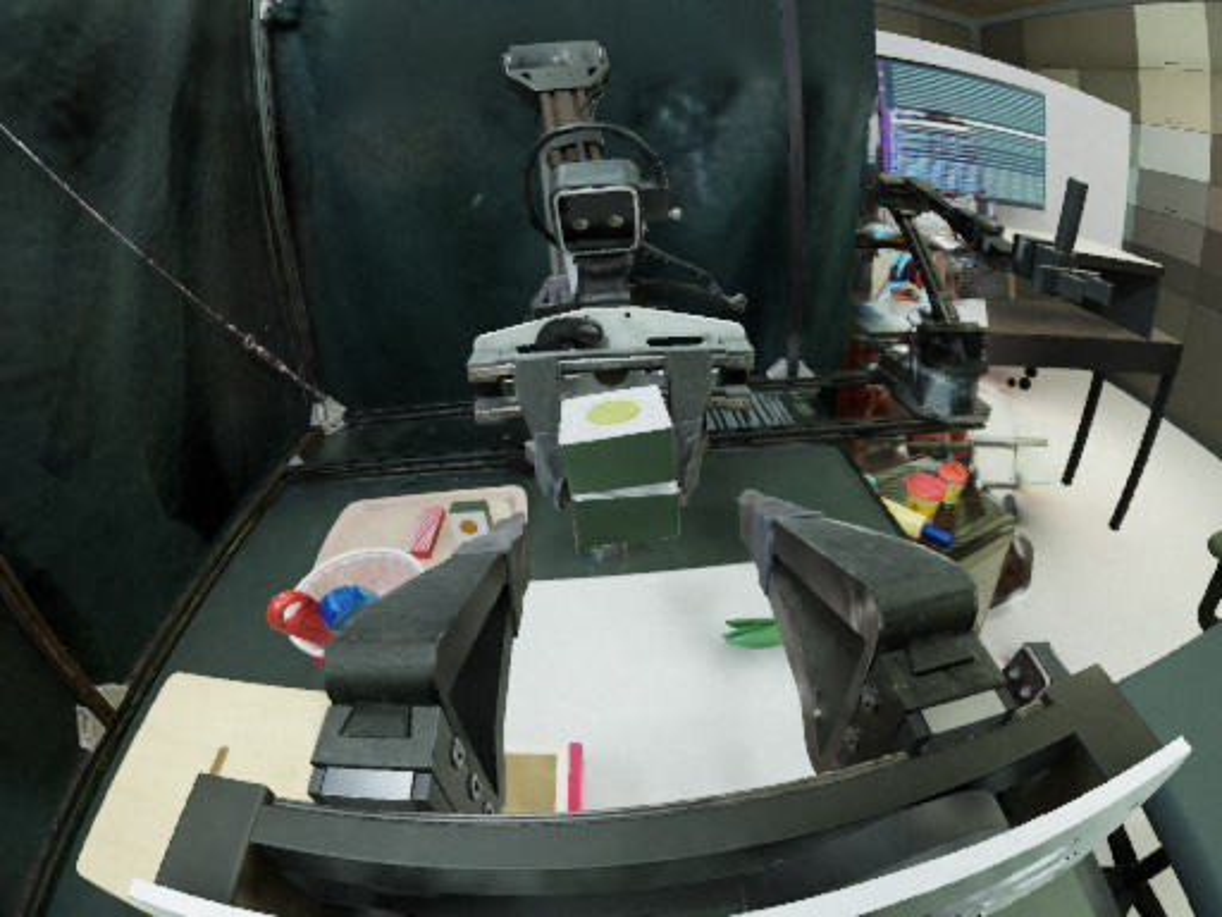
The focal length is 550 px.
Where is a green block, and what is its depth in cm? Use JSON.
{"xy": [647, 514], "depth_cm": 19.0}
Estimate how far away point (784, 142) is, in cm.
66.1
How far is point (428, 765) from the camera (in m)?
0.063
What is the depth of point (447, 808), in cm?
6.6
